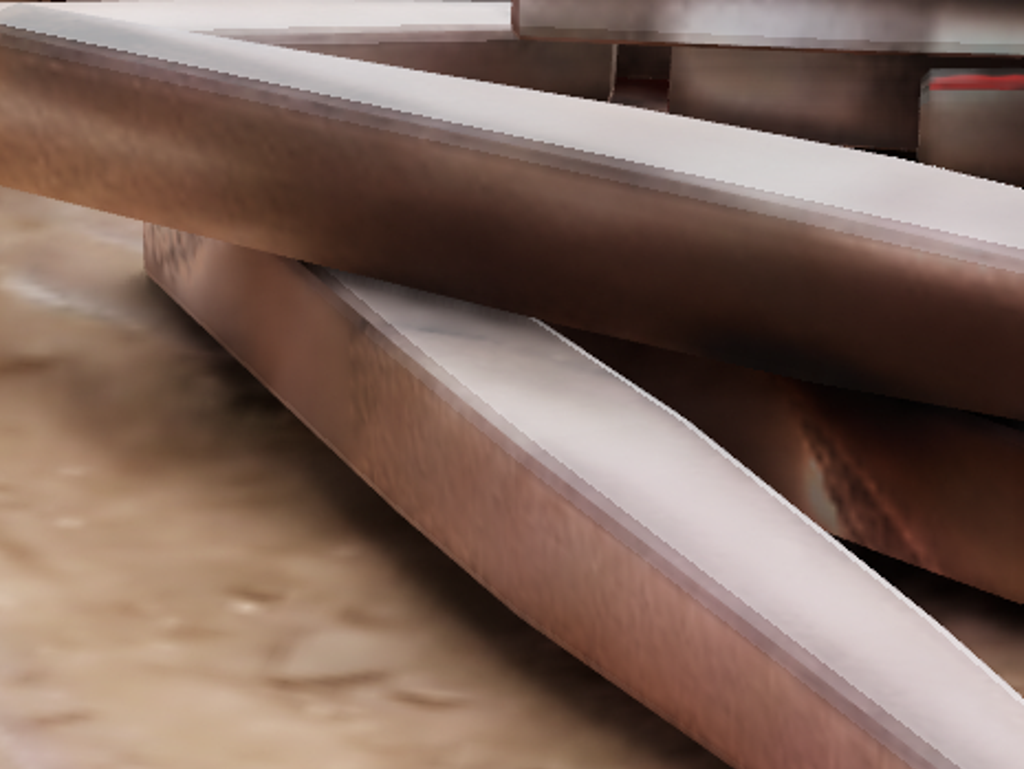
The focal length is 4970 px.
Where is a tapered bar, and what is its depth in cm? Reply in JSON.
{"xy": [857, 670], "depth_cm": 42.5}
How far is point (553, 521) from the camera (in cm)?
46.6
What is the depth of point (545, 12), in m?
0.602
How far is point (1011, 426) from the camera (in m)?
0.472
